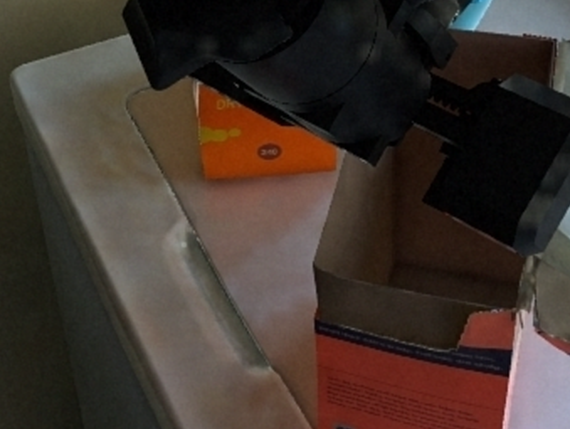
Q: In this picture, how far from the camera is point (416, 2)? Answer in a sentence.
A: In camera coordinates, point (416, 2) has a depth of 40.2 centimeters.
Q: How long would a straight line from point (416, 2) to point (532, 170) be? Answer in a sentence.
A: A straight line from point (416, 2) to point (532, 170) would be 9.1 centimeters long.
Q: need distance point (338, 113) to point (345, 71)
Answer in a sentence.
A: Taking depth into account, point (338, 113) and point (345, 71) are 2.2 centimeters apart.
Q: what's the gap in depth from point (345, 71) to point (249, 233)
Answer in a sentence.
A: Relative to point (345, 71), point (249, 233) is further back by 49.9 centimeters.
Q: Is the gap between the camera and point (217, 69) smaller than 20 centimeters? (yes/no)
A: No
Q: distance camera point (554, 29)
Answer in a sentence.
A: Measured from the camera, point (554, 29) is 110.7 centimeters away.
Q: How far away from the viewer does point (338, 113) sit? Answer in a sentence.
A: By my estimate, point (338, 113) is 44.5 centimeters from the camera.
